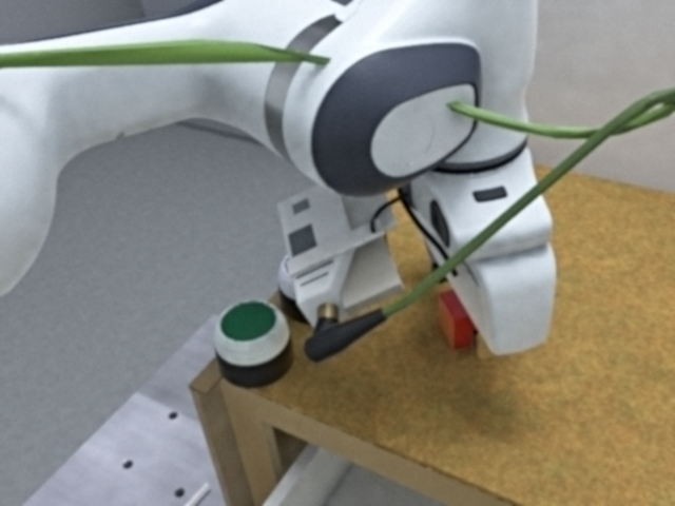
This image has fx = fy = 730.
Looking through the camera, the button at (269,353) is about 0.57 metres away.
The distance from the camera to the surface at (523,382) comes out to 0.57 metres.
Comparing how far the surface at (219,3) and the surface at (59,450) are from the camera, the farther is the surface at (59,450).
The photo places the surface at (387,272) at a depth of 0.44 metres.
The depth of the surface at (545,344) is 0.59 metres.
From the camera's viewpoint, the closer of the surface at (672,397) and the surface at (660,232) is the surface at (672,397).
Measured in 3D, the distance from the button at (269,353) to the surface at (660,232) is 0.39 metres.
